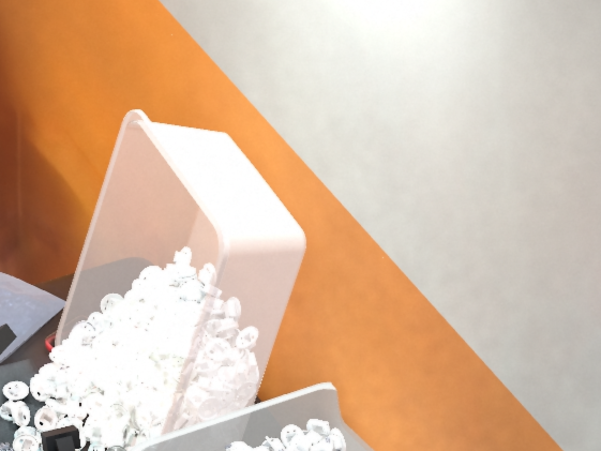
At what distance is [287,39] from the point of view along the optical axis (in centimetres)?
366.8

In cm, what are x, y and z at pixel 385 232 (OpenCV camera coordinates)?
(9.9, 0.9, 357.1)

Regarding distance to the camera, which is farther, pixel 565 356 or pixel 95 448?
pixel 95 448

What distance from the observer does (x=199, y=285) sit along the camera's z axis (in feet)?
12.919

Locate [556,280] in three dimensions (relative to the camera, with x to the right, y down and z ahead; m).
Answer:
(0.270, 0.058, 3.230)

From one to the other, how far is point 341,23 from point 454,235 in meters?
0.297

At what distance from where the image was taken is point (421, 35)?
11.012 feet

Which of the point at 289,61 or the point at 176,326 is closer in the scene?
the point at 289,61

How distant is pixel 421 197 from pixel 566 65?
41.3 centimetres

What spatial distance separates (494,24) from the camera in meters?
3.203

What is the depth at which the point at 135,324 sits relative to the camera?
13.088 feet

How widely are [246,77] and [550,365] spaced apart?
696 millimetres

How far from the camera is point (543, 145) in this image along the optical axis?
3177 mm

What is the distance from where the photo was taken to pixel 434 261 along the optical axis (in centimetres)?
347.6

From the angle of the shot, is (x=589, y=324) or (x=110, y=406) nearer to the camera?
(x=589, y=324)

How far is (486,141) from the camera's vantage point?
328.7 cm

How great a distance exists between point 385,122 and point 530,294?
0.317 meters
